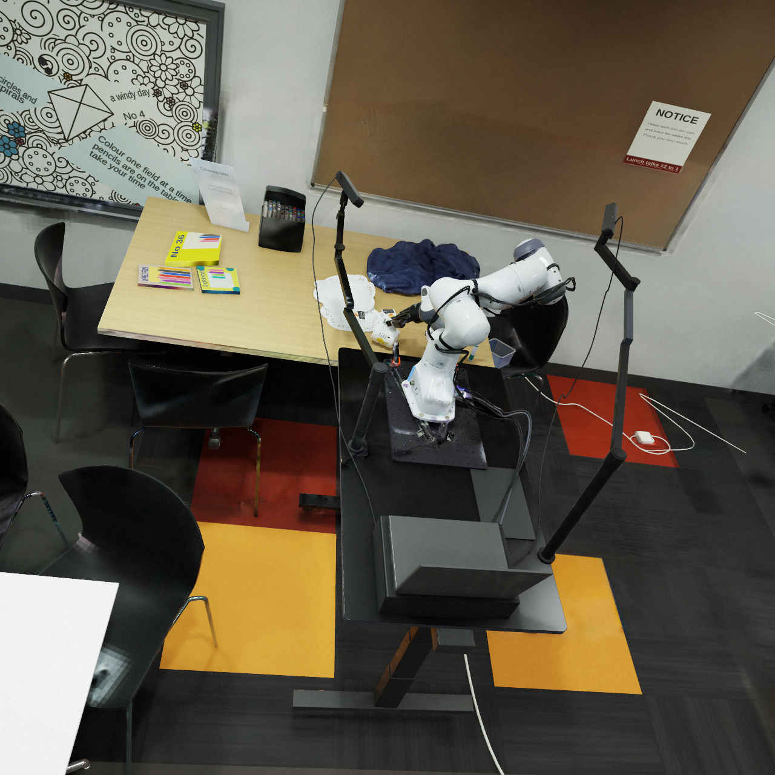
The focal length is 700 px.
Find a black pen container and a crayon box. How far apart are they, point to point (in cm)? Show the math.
Black pen container: at (280, 217), depth ≈ 298.0 cm
Crayon box: at (227, 276), depth ≈ 279.2 cm
Gap across the image ≈ 33.3 cm
Depth gap = 298.0 − 279.2 = 18.8 cm
Straight-line distance = √(gap across the image² + depth gap²) = √(33.3² + 18.8²) = 38.2 cm
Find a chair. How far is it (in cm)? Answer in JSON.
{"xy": [82, 315], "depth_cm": 292.9}
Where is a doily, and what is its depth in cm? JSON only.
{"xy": [362, 289], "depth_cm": 293.2}
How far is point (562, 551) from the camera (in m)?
3.151
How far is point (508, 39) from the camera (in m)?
2.730
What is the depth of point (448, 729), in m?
2.476
